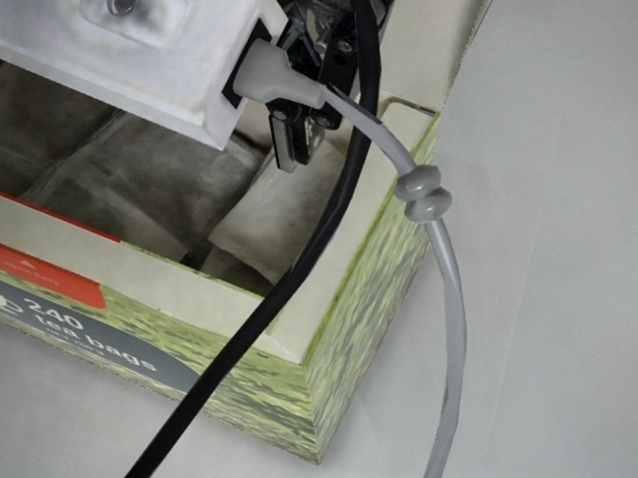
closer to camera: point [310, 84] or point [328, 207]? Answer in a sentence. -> Point [310, 84] is nearer the lens.
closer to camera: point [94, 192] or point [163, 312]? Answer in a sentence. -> Point [163, 312] is nearer the lens.
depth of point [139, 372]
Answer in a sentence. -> It's about 515 mm away.
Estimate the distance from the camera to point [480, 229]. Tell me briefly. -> Estimated at 578 mm.
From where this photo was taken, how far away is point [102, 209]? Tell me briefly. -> Estimated at 511 mm.
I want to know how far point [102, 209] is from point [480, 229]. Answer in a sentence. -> I get 197 mm.
